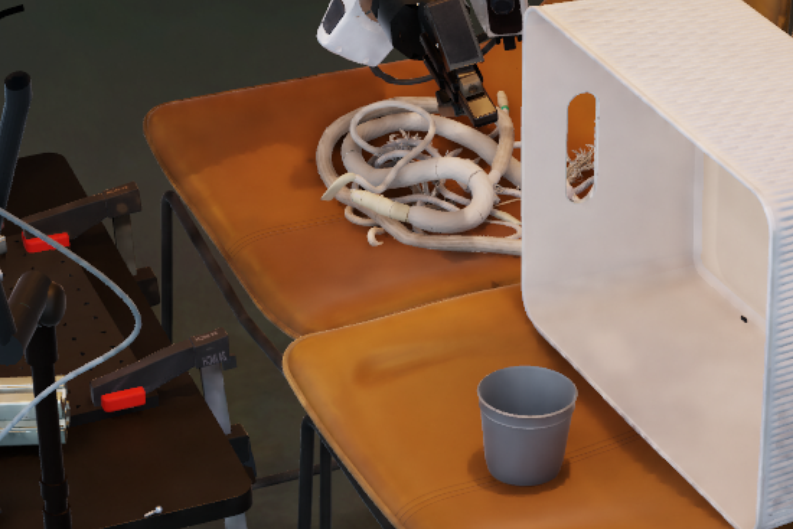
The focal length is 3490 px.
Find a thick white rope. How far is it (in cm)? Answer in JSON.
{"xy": [479, 215], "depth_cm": 301.9}
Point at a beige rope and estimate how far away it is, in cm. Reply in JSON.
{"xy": [483, 241], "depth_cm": 296.0}
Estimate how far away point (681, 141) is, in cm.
284.7
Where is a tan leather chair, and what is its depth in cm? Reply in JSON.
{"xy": [405, 424], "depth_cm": 276.4}
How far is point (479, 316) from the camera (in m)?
2.85
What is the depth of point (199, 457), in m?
2.71
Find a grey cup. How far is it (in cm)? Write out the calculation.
Location: (511, 436)
Edge pixels: (527, 366), (527, 487)
Size in the image = 487 - 366 = 121 px
Actual size: about 9.6 cm
Distance = focal length * actual size / size in the image = 3490 * 9.6 / 121 = 276.9 cm
